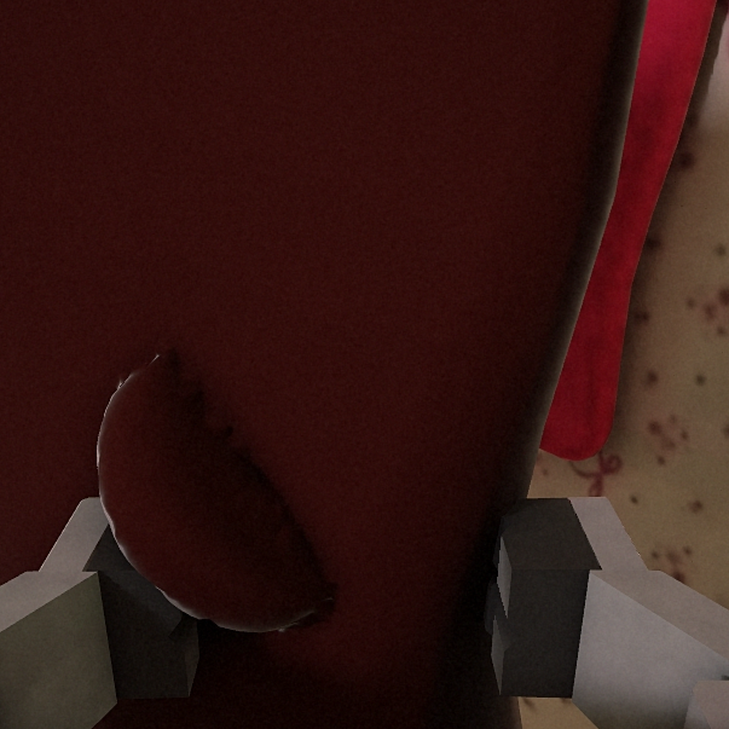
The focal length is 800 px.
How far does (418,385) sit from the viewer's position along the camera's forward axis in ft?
0.273

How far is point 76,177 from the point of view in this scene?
94mm

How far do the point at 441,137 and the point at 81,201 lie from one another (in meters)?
0.045

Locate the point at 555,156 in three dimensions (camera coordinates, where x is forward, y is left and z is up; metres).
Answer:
(0.074, -0.017, 0.019)

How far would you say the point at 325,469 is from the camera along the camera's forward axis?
9.0 cm

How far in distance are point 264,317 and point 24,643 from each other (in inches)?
1.60

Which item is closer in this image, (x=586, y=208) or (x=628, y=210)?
(x=586, y=208)

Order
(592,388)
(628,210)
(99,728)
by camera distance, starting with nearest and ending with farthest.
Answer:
(99,728) < (628,210) < (592,388)

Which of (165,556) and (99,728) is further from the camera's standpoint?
(99,728)

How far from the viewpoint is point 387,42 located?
7.6 cm

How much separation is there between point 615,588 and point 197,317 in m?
0.054

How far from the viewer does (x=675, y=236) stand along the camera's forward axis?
0.815 ft

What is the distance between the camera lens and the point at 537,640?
88 millimetres

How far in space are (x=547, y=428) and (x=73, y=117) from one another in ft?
0.714

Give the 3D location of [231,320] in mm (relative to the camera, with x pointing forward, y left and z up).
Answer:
(91, 15, 5)

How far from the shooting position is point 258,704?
99 mm

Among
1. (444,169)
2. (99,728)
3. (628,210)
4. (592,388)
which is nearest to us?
(444,169)

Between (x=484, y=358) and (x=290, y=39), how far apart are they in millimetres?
37

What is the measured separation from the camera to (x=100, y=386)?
9.8cm

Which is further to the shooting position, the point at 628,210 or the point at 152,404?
the point at 628,210

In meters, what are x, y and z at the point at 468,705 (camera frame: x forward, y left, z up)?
(0.104, -0.014, -0.045)

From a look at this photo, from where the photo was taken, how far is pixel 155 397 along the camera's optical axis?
0.089m
